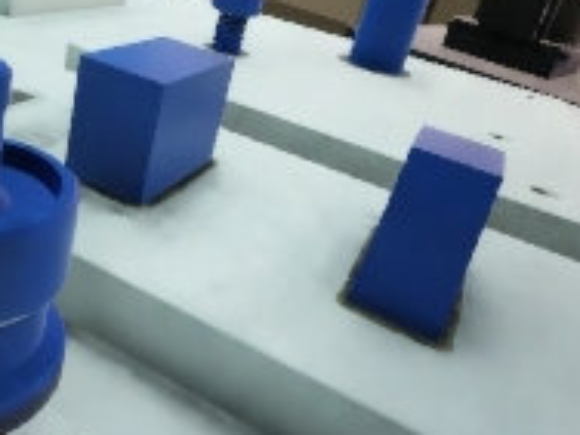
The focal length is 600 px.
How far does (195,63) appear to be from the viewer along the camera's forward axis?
0.250 feet

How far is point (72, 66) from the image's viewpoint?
128 mm

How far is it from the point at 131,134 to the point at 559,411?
1.98 inches

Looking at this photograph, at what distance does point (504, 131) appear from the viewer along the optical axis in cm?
15.2

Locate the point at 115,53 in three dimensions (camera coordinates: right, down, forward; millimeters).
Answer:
(-22, -20, 71)

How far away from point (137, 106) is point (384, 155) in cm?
5.8

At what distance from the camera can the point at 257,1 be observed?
0.484 ft

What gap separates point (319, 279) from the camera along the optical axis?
7.1 cm

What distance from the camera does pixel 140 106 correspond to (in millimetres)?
67

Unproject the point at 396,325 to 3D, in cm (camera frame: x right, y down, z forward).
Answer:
(1.0, 1.1, 6.7)

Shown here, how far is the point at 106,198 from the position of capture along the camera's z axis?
7.2 cm

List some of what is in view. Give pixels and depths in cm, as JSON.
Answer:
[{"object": "small blue fastener", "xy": [236, 4], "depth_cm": 14.5}, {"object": "small blue angular peg", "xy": [430, 183], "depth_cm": 6.5}]

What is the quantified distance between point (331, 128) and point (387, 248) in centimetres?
5.8

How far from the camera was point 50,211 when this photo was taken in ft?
0.106

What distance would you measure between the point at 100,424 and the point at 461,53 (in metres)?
0.345
